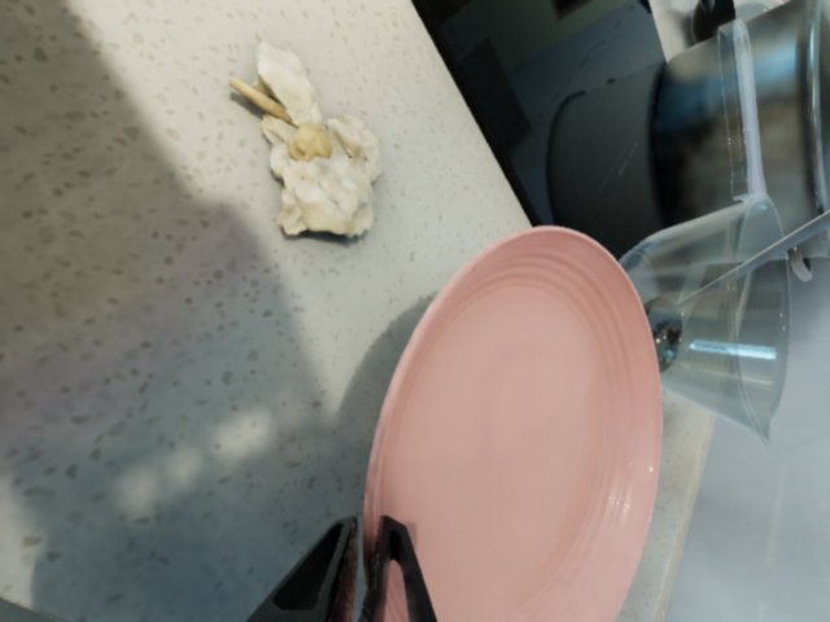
### Along the tool's pointing axis, how far past the tip is the ladle near x=786, y=244, in inches? Roughly is fine.
~8 in.

### How far does the clear glass pot near x=699, y=322 lie from the point of view of this shot, in inches? Roughly is fine.
~10 in.

### Vertically, in the gripper's view, how far is the ladle near x=786, y=244 from the jaws' center line, in inches? Roughly is fine.
Up: 5 in.

